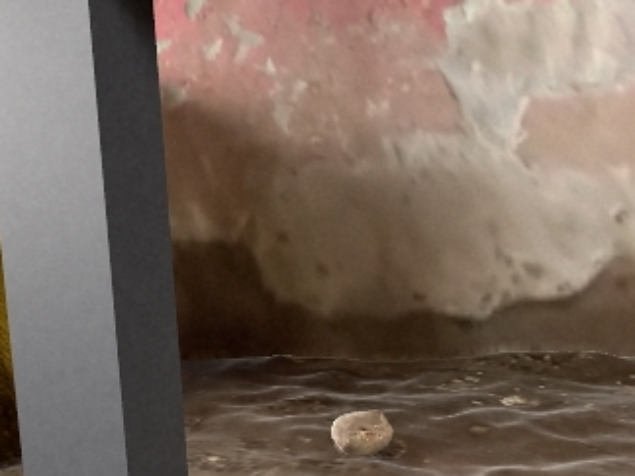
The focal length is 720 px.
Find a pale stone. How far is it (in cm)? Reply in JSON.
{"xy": [371, 429], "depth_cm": 42.5}
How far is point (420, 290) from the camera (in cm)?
66.6
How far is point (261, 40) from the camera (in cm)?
66.5
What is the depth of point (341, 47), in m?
0.652
